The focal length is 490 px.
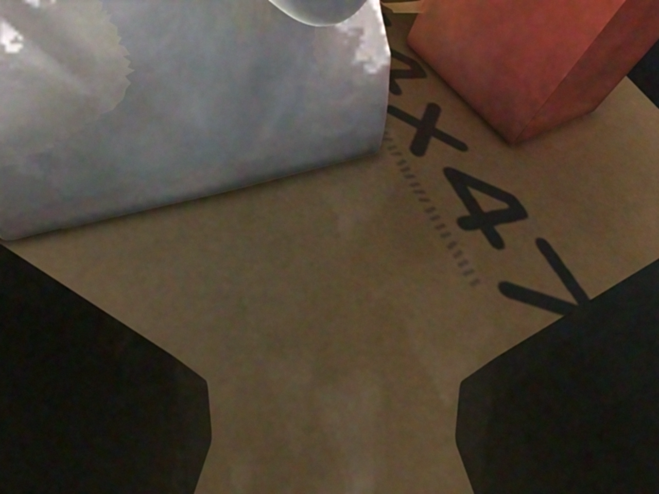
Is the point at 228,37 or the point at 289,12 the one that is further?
the point at 228,37

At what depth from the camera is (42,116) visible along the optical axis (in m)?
0.157

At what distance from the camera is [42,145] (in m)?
0.161

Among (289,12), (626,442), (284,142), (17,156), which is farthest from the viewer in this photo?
(284,142)

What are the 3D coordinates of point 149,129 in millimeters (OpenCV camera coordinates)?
(-65, -42, 176)

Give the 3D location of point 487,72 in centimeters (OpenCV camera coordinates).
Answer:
(9.6, -10.6, 29.5)

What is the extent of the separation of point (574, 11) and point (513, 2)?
35mm

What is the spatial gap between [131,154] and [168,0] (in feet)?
0.178

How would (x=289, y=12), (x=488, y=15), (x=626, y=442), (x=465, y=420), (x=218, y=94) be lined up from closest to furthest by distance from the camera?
1. (x=626, y=442)
2. (x=465, y=420)
3. (x=289, y=12)
4. (x=218, y=94)
5. (x=488, y=15)

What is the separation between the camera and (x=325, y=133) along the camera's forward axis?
22.6 cm

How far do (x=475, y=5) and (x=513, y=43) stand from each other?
0.111ft

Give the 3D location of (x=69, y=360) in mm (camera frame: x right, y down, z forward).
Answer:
(-21, 9, 40)

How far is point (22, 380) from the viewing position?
1.34 inches

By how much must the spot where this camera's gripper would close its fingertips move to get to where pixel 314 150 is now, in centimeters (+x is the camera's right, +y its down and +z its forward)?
(-0.8, -7.2, 14.8)

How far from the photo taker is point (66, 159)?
0.167 meters

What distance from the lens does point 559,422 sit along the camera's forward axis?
4.7 cm

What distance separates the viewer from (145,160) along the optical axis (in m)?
0.182

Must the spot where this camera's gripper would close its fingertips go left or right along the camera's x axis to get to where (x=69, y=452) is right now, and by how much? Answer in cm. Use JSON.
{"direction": "left", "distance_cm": 2.2}

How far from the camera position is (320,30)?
199 millimetres

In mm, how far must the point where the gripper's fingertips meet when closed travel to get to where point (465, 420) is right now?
21

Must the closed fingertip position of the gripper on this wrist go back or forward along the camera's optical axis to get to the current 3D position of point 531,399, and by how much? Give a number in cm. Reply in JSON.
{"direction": "back", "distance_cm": 2.8}

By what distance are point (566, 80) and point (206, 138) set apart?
19.9cm

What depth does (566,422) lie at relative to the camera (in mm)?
46

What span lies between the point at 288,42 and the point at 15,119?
0.321 feet

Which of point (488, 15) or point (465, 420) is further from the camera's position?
point (488, 15)

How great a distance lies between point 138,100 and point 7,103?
39 mm
